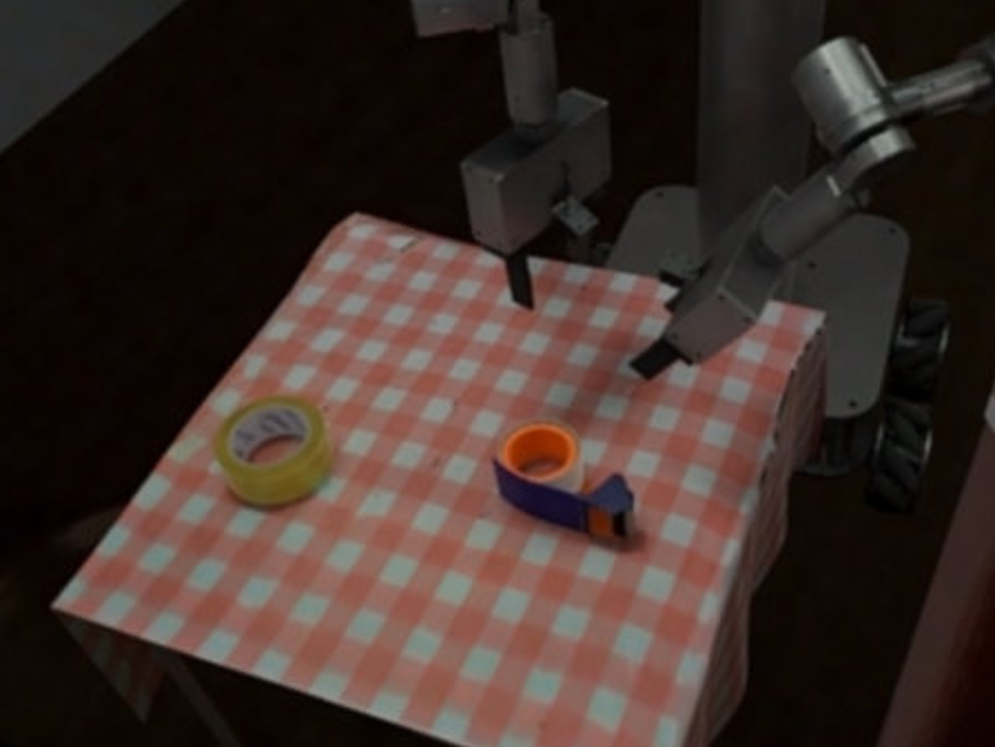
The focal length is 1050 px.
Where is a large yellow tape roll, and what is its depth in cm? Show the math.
Position in the image: (271, 420)
Opposite edges: (225, 474), (325, 424)
Size in pixels = sqrt((325 - 225)^2 + (474 - 424)^2) = 112 px
Physical size: about 10.7 cm
Depth = focal length * physical size / size in pixels = 1050 * 10.7 / 112 = 100.3 cm
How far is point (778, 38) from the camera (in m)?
1.299
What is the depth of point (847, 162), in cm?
76.6
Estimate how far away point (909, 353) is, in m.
1.801
